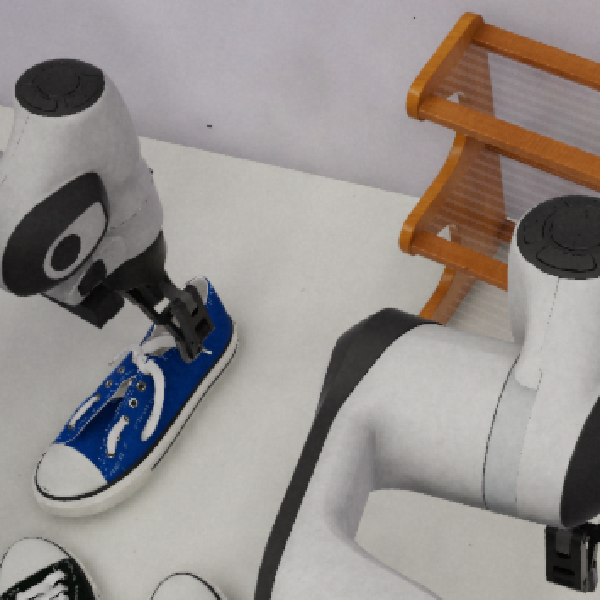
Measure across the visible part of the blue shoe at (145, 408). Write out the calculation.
True size ≈ 8.6 cm
Edge pixels: (105, 379), (181, 434)
Apparent size = √((181 - 105)² + (434 - 379)²) = 94 px
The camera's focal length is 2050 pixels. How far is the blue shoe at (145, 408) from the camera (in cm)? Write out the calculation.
Distance from the camera = focal length × true size / apparent size = 2050 × 8.6 / 94 = 187.6 cm
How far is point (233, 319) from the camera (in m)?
1.945
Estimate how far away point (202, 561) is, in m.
1.814
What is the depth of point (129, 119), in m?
1.599
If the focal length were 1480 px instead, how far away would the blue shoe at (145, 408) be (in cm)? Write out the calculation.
Distance from the camera = focal length × true size / apparent size = 1480 × 8.6 / 94 = 135.4 cm
